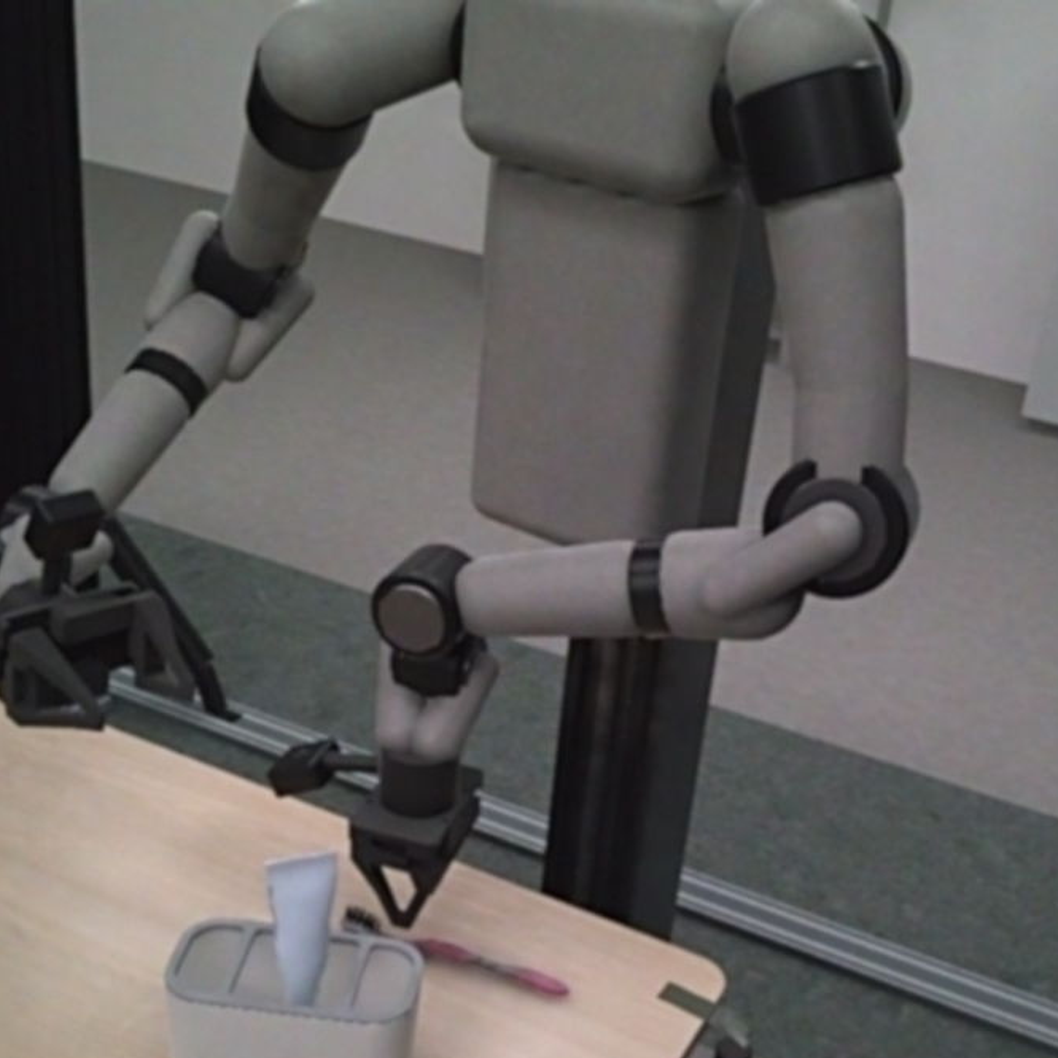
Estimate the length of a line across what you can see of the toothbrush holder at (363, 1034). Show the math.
True size ≈ 14.9 cm
Edges: (167, 1018), (413, 1049)
Size in the image = √((413 − 167)² + (1049 − 1018)²) = 248 px
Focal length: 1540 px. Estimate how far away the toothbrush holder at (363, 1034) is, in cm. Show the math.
Distance from the camera = focal length × true size ÷ size in the image = 1540 × 14.9 ÷ 248 = 92.5 cm
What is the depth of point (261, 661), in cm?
266.7
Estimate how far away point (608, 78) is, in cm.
97.3
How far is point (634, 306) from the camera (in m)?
1.054
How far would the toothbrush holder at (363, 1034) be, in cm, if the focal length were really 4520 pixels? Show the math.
Distance from the camera = focal length × true size ÷ size in the image = 4520 × 14.9 ÷ 248 = 271.6 cm
